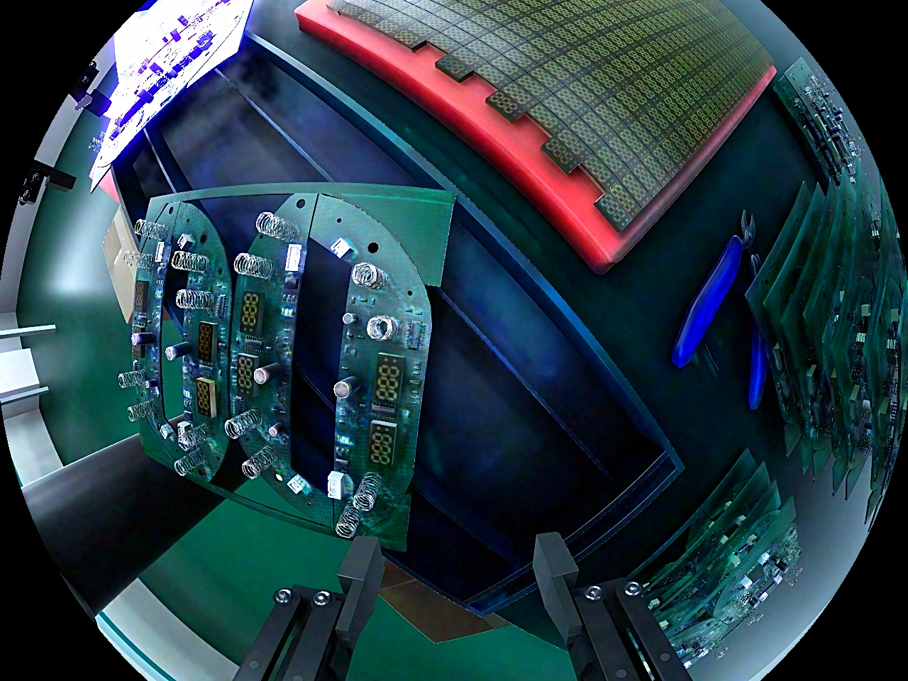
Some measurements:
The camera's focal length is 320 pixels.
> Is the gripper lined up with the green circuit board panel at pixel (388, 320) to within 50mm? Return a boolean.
False
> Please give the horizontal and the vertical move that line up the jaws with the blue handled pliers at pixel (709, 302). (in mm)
156 right / 86 up
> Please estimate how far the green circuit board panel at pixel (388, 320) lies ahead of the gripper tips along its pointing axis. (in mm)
30
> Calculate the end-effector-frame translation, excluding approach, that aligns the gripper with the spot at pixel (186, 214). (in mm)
148 left / 134 up
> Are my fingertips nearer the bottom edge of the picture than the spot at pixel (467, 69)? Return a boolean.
True
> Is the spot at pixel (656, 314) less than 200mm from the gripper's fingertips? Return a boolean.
True
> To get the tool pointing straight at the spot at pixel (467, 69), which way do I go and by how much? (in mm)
6 right / 206 up
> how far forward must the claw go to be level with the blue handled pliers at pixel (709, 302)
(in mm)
75
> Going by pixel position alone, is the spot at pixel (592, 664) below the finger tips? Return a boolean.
True
